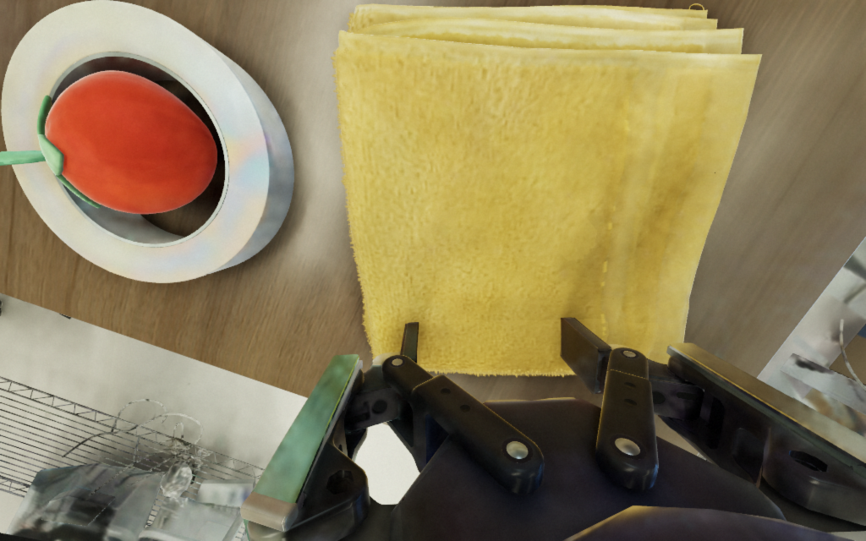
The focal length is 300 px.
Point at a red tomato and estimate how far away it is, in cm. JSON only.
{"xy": [161, 152], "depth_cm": 11.4}
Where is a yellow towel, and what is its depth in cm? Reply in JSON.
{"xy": [457, 233], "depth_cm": 13.6}
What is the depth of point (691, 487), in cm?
6.6
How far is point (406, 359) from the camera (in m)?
0.115
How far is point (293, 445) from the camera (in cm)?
7.2
